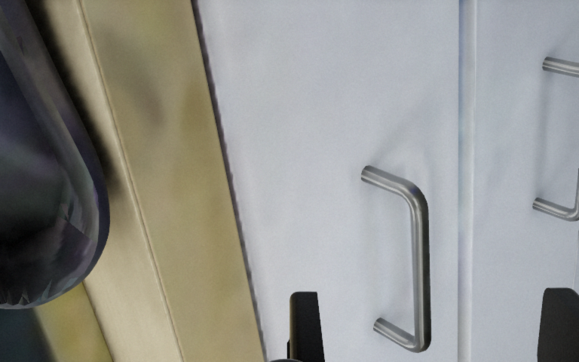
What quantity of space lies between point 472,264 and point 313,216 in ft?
0.507

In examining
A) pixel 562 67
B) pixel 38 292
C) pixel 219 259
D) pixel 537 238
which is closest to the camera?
pixel 38 292

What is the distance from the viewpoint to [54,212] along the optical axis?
10.02 inches

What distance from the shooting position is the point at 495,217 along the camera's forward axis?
42.5 centimetres

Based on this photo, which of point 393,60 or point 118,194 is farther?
point 393,60

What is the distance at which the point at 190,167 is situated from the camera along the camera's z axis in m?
0.250

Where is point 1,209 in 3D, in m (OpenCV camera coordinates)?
(-0.103, 0.010, 0.244)

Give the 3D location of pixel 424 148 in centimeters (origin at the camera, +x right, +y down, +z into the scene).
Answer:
(7.1, -1.7, 35.9)

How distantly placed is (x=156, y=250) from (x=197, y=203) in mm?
23

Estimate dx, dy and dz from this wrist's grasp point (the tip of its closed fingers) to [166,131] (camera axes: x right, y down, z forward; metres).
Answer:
(-0.076, -0.051, 0.070)

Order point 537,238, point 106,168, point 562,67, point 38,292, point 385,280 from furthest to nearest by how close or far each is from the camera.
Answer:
point 537,238
point 562,67
point 385,280
point 106,168
point 38,292

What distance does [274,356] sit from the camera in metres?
0.323

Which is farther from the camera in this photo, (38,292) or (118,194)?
(118,194)

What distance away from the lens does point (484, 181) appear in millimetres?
400

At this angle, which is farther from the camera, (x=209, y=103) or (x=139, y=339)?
(x=139, y=339)

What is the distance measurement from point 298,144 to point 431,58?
0.094 meters

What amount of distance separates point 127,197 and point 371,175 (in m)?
0.127

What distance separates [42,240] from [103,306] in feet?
0.268

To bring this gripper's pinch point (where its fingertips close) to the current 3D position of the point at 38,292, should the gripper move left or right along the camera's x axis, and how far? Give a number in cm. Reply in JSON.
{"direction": "left", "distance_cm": 11.2}

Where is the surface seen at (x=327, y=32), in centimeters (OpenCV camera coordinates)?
(1.6, -6.1, 28.2)

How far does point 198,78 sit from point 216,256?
7.3cm

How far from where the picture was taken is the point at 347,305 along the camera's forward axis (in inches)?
13.89

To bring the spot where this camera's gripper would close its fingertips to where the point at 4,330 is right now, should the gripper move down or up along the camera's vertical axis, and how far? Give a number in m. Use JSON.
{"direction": "down", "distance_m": 0.032}

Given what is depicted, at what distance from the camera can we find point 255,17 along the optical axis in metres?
0.253

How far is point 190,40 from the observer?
9.18 inches

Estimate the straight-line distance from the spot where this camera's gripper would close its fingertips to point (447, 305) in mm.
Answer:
275

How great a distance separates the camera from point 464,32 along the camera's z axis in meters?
0.350
